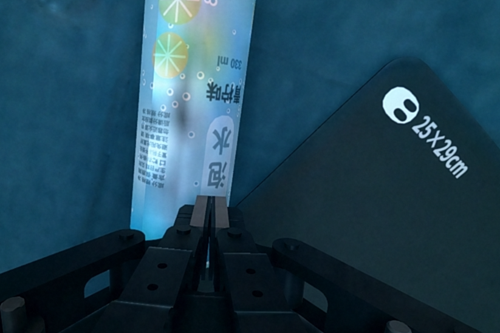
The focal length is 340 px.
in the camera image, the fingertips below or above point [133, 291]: Above.
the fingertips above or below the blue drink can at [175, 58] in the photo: Below.
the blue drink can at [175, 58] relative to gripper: 16 mm left, 71 mm up, 18 mm forward.
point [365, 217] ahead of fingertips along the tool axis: 67 mm.
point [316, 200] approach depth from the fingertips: 67 mm.
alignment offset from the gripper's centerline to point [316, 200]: 68 mm right, 14 mm down.
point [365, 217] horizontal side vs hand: Right.
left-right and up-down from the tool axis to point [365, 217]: 100 mm right, 26 mm down.
